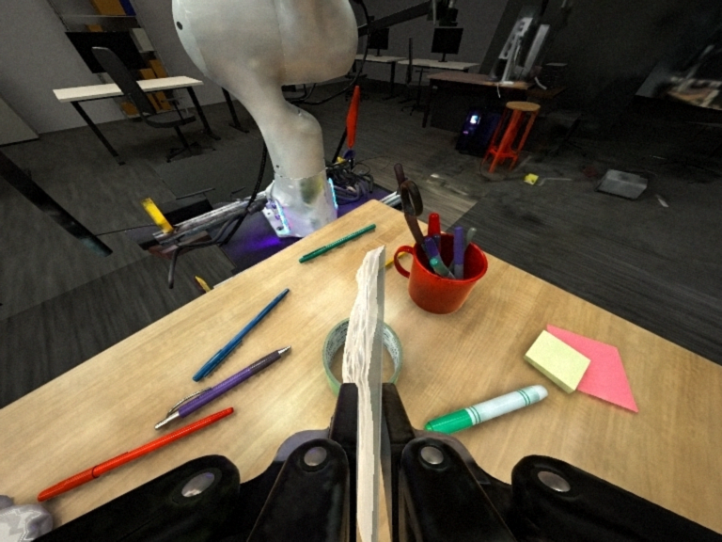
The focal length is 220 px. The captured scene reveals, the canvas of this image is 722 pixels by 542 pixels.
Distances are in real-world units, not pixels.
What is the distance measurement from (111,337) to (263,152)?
5.487 ft

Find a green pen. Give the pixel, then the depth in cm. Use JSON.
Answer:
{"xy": [314, 254], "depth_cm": 38.2}

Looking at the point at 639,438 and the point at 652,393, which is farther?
the point at 652,393

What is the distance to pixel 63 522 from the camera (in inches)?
7.15

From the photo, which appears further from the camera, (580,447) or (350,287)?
(350,287)

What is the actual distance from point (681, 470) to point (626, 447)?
0.130ft

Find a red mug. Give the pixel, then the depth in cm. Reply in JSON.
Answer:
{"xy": [426, 289], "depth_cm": 27.9}

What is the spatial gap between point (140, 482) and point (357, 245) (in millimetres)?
371

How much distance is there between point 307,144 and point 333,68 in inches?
4.67

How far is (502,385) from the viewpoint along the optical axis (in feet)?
0.819

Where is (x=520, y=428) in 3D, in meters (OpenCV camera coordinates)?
(0.160, 0.158, 0.223)

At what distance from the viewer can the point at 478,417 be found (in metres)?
0.217

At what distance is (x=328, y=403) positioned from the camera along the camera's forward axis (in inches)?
9.39

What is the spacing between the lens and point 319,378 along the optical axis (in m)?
0.255

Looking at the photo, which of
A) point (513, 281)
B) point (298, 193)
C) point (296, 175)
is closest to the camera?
point (513, 281)

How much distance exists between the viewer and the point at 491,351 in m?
0.276

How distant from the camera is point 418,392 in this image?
245mm

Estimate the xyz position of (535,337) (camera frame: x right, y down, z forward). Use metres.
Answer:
(0.226, 0.086, 0.288)

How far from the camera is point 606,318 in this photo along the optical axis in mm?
306
